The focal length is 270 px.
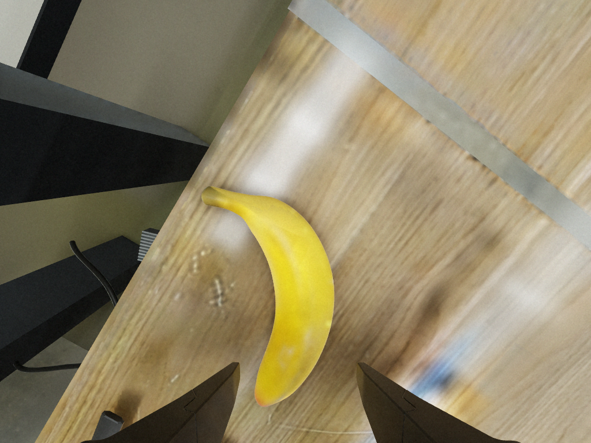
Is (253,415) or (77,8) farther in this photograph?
(77,8)

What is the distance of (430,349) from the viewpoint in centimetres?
21.0

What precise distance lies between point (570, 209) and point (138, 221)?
1.207m

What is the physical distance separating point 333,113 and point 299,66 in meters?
0.036

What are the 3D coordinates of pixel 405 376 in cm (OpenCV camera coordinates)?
(8.9, 12.5, 21.5)

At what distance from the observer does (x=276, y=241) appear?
15.2 centimetres

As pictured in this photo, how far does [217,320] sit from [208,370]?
0.045 m

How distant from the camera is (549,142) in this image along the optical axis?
179 millimetres

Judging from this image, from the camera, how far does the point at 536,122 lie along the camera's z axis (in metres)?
0.176

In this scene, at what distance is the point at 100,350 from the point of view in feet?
0.680

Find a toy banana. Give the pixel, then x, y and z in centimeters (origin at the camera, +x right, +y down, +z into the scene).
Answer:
(300, 344), at (0.3, 7.5, 16.3)

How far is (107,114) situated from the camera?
0.483m

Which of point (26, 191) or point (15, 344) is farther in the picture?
point (15, 344)

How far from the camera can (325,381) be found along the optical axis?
0.706 ft

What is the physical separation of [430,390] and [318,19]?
284 millimetres

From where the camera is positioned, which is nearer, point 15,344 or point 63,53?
point 15,344

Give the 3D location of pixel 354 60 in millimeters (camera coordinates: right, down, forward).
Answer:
(37, -101, 168)

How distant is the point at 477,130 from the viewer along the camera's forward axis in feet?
0.580
